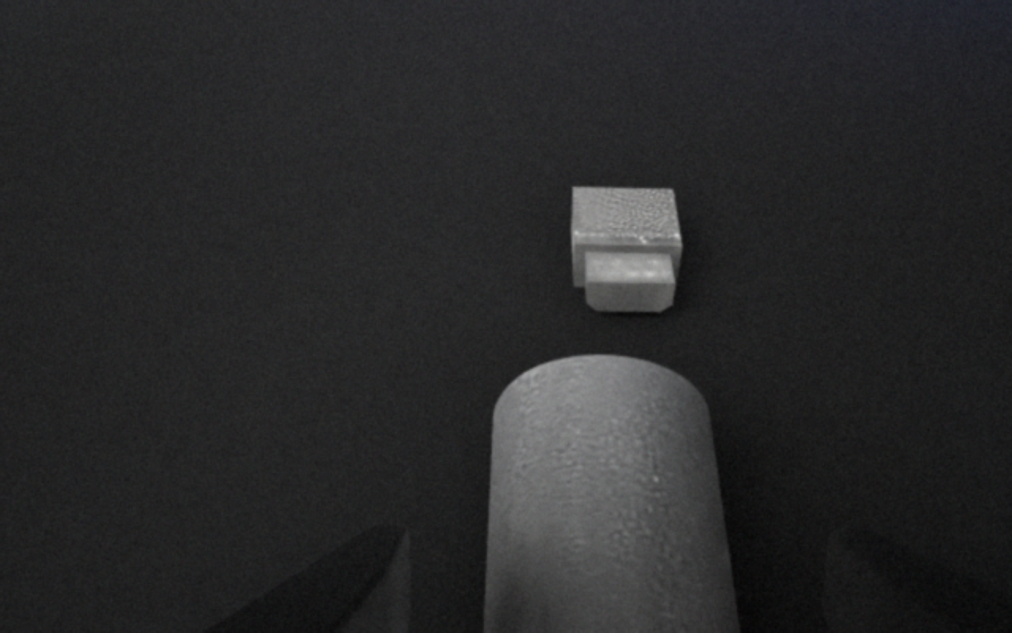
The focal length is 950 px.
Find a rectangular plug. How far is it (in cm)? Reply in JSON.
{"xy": [634, 228], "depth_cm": 18.8}
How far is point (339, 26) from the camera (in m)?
0.266
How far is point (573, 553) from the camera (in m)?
0.118
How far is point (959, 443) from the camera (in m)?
0.167
